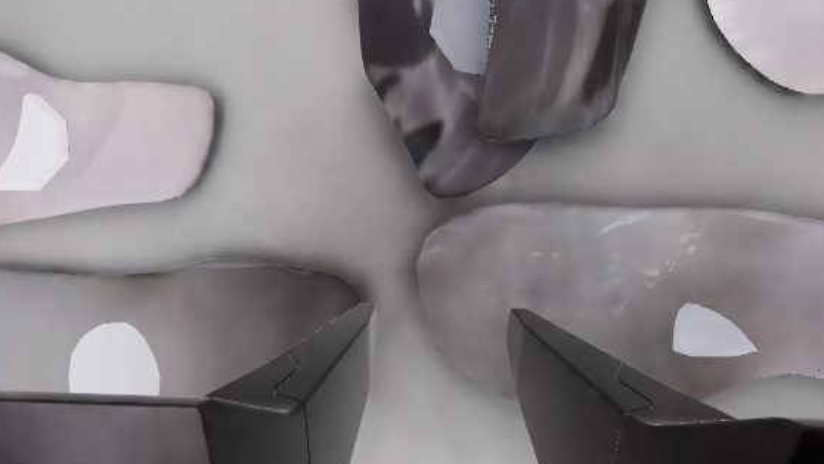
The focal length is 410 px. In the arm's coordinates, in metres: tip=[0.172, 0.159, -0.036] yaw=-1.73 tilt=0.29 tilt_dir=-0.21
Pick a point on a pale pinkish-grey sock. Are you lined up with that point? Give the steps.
Pale pinkish-grey sock: pixel (102, 136)
Where the gripper would land: (438, 315)
Gap right in the image ≈ -0.098 m
Gap up in the image ≈ 0.049 m
Image right, in the arm's axes = (cos(yaw), sin(yaw)) = (cos(-1.73), sin(-1.73)) = (-0.159, -0.987)
Image up, in the arm's axes = (-sin(yaw), cos(yaw)) = (0.987, -0.159)
Move = gap right * image right + gap up * image up = -0.098 * (-0.159, -0.987) + 0.049 * (0.987, -0.159) = (0.064, 0.089) m
New position = tip + move = (0.172, 0.159) + (0.064, 0.089) = (0.236, 0.248) m
Distance to move = sqrt(0.064^2 + 0.089^2) = 0.110 m
Lined up (within 0.02 m)? 0.110 >= 0.02, so no
